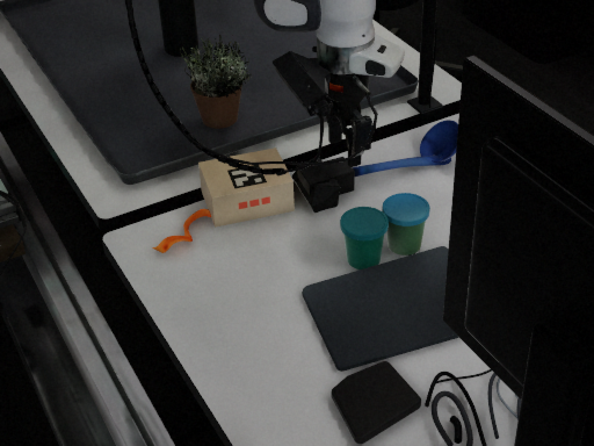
[request] Which of the potted plant at (224, 95) and the dark rounded rectangular slab at (337, 306) is the camera farther from?
[reply] the potted plant
[request] Of the tub at (397, 235) and the small black slab at (389, 394), which lies nearer to the camera?
[reply] the small black slab
[request] Depth ordering question: the spot at (108, 310) in front of the spot at (231, 294) relative to the camera?
[reply] no
[request] how far away is the spot at (347, 188) from the camera in this shot
(Unit: metres)
[reply] 1.67 m
[request] Report the depth value at the spot at (573, 351). (Unit: metres)
[reply] 0.80 m
